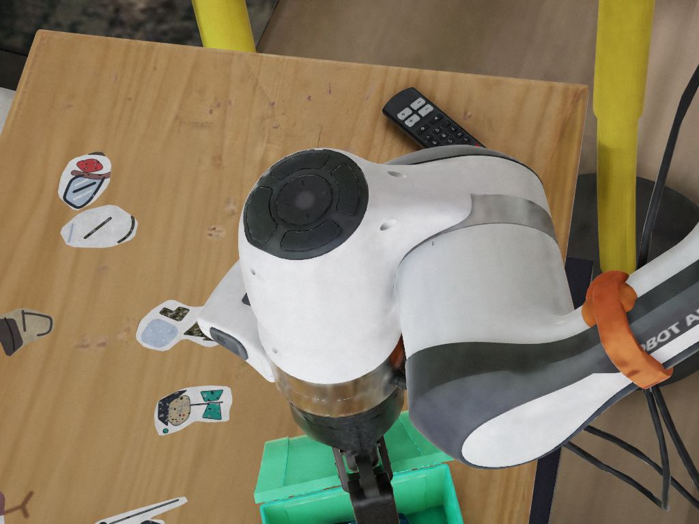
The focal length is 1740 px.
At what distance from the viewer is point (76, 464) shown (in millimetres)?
1344

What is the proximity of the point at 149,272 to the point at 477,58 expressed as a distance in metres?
1.348

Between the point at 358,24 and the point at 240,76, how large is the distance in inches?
48.47

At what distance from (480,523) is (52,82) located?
22.19 inches

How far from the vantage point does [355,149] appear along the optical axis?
148.1cm

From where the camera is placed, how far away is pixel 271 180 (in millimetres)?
939

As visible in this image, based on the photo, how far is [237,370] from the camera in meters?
1.377

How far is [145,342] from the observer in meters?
1.397

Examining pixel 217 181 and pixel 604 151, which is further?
pixel 604 151

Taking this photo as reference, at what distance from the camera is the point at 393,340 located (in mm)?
1015

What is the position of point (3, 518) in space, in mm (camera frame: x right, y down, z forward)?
(-263, 195, 1325)

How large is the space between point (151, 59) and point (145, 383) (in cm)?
32.6

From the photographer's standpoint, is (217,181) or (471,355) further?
(217,181)

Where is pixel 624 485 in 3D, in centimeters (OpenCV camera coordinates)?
(36.5, 29.6, 230.3)

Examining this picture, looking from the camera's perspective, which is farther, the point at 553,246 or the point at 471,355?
the point at 553,246

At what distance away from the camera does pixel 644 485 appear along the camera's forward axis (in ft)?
7.550

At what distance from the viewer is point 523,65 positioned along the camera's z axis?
2.676 metres
